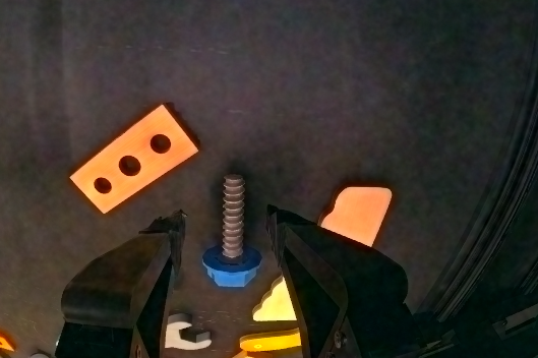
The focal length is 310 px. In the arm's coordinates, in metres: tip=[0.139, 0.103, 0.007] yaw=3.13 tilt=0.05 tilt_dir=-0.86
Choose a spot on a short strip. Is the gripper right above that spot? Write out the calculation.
Short strip: pixel (110, 154)
Where the gripper would land: (225, 195)
Gap right in the picture: about -0.059 m
Gap up in the picture: about 0.024 m
Picture right, in the arm's axes = (cos(yaw), sin(yaw)) = (cos(3.13), sin(3.13)) = (-1.000, 0.012)
Picture up, in the arm's axes = (-sin(yaw), cos(yaw)) = (-0.012, -1.000)
Move = gap right * picture right + gap up * picture up = -0.059 * (-1.000, 0.012) + 0.024 * (-0.012, -1.000) = (0.059, -0.025) m
Goal = tip + move = (0.139, 0.103) + (0.059, -0.025) = (0.198, 0.078) m
Distance to move = sqrt(0.059^2 + (-0.025)^2) = 0.064 m
Lined up (within 0.02 m)? 0.064 >= 0.02, so no
